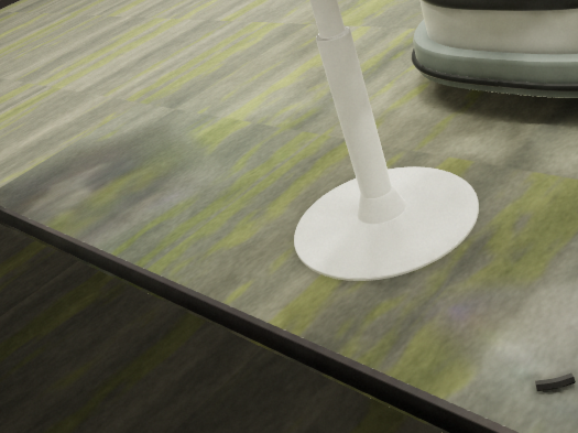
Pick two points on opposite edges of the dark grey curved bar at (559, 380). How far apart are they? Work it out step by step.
Physical size ≈ 4.3 cm
Edges: (536, 386), (574, 378)
Size in pixels = sqrt((574 - 536)^2 + (386 - 378)^2) = 39 px
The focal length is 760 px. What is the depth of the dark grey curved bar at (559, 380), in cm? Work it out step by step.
Depth = focal length * physical size / size in pixels = 760 * 4.3 / 39 = 83.8 cm
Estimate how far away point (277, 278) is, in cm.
116.9
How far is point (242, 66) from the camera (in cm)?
200.6
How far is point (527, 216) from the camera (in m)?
1.130
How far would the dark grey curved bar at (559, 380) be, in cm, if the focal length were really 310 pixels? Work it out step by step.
Depth = focal length * physical size / size in pixels = 310 * 4.3 / 39 = 34.2 cm
